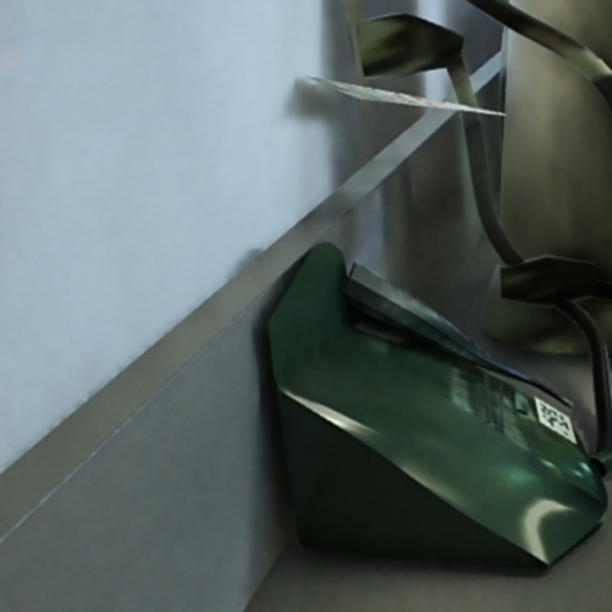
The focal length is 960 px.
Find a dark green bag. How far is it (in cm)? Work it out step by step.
Position in the image: (379, 478)
Opposite edges: (273, 364), (563, 557)
Size in the image = √((563 - 273)² + (557 - 364)²) = 348 px
True size ≈ 11.9 cm
Distance from the camera = focal length · true size / size in the image = 960 · 11.9 / 348 = 32.8 cm
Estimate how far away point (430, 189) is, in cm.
53.7
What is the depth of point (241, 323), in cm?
31.9
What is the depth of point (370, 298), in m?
0.39
